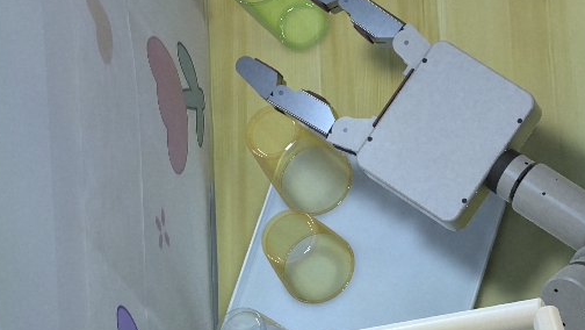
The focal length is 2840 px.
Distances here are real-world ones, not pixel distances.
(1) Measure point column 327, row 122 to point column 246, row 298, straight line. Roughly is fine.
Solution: 0.3 metres
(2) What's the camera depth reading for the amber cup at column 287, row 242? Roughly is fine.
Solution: 2.9 metres
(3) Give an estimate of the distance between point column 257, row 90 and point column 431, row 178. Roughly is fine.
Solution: 0.2 metres
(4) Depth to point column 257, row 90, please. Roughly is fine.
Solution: 2.9 metres
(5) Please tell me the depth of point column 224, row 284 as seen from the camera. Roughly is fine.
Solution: 3.0 metres
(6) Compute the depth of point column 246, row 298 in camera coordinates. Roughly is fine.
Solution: 3.0 metres
